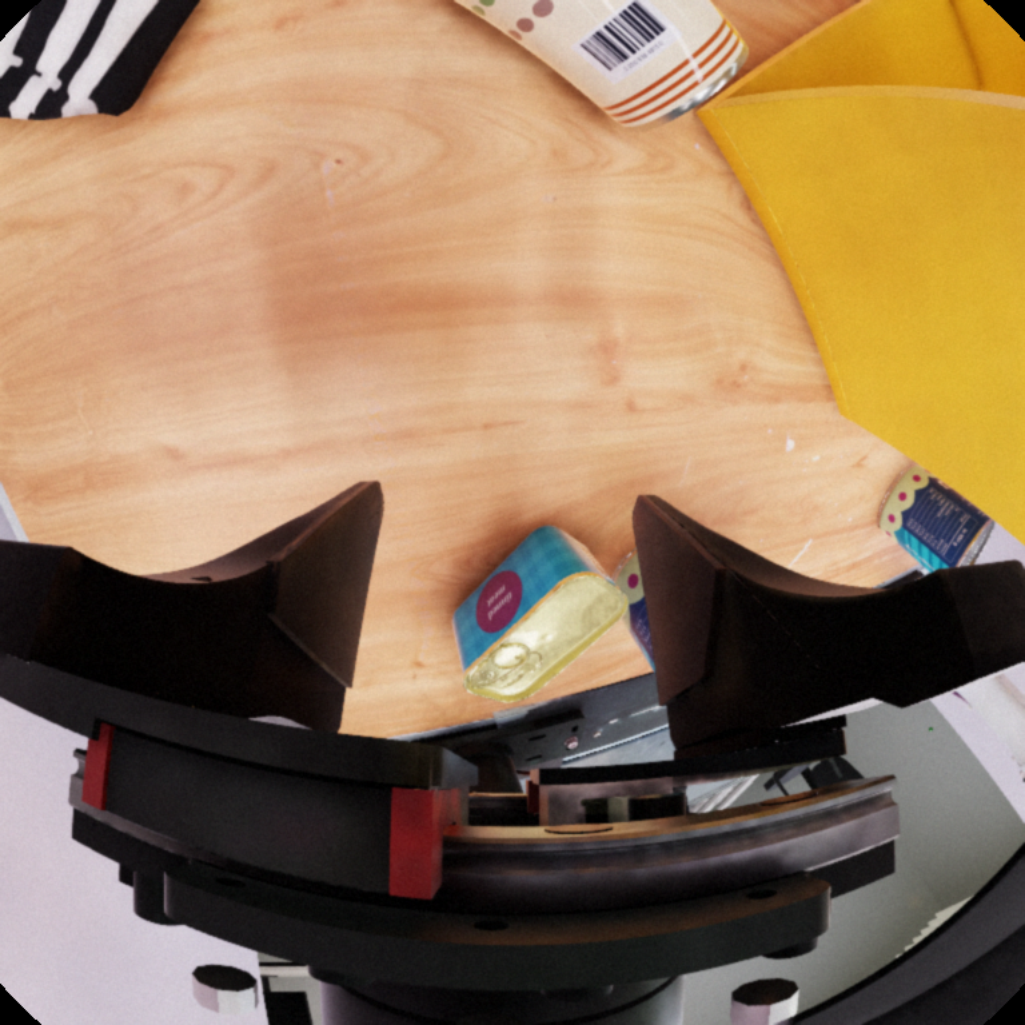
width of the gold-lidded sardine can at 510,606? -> 3.7 in
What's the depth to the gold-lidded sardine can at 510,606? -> 9.6 in
